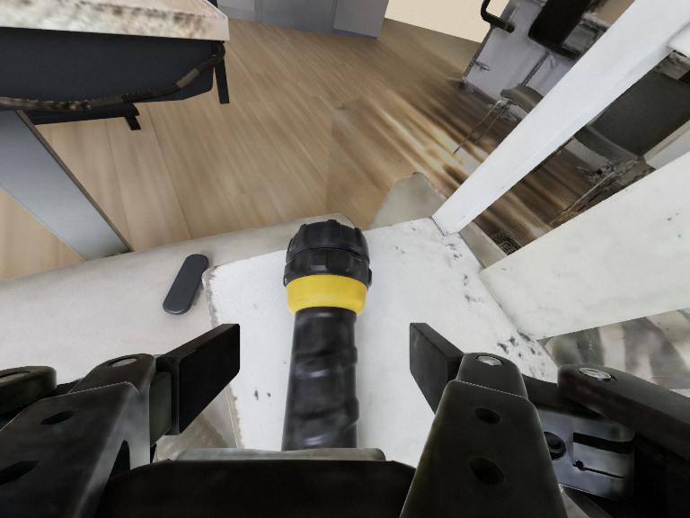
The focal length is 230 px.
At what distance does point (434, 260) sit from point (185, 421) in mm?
252

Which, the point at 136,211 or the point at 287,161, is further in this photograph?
the point at 287,161

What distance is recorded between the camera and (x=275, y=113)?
162.7 cm

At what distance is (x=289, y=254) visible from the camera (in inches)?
6.67

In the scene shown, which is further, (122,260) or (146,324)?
(122,260)

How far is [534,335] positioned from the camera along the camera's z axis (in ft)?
0.776

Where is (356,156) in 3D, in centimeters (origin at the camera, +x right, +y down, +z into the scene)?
(7.8, -71.2, 160.0)

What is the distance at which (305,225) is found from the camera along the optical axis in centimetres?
17.1

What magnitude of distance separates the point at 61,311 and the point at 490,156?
58.5 cm

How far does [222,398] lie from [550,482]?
0.478 metres

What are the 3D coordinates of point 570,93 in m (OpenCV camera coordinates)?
(0.164, -0.120, 0.169)

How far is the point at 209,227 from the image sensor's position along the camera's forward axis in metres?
0.987

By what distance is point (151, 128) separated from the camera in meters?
1.225

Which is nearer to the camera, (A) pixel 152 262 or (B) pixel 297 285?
(B) pixel 297 285

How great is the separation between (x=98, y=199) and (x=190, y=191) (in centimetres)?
31.6

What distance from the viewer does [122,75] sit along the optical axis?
0.312 m

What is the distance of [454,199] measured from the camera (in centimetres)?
26.8

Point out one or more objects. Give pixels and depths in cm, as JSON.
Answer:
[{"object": "dark grey remote", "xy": [183, 280], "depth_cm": 38.9}, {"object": "torch", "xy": [313, 406], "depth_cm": 12.2}]
